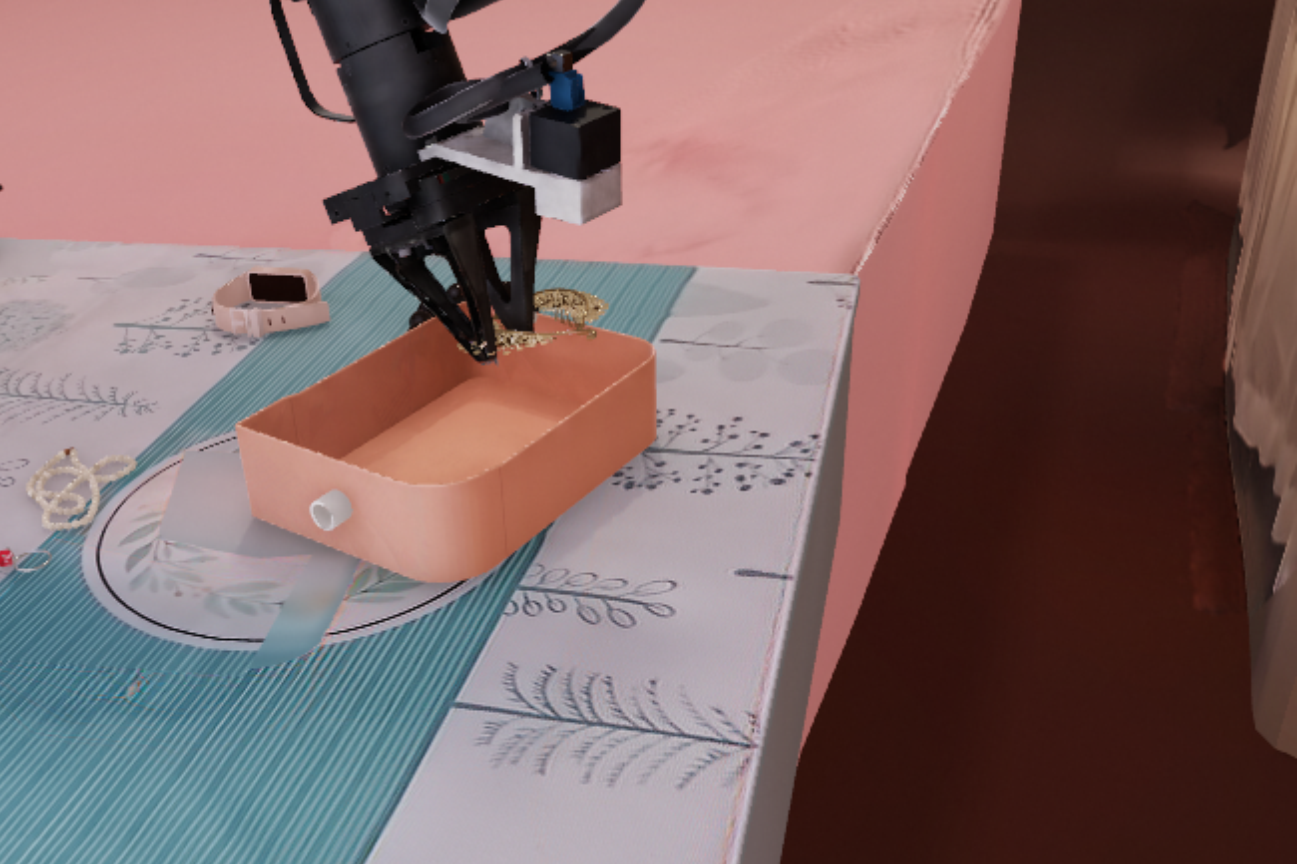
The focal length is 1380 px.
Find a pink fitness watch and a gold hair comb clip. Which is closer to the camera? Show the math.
Pink fitness watch: at (292, 316), depth ~ 88.3 cm
Gold hair comb clip: at (587, 308), depth ~ 70.0 cm
Depths: 70.0 < 88.3
Answer: gold hair comb clip
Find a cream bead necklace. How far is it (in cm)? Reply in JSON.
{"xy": [42, 475], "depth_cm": 73.3}
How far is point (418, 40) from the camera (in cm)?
64.5
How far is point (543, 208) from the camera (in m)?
0.610
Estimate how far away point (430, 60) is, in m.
0.637
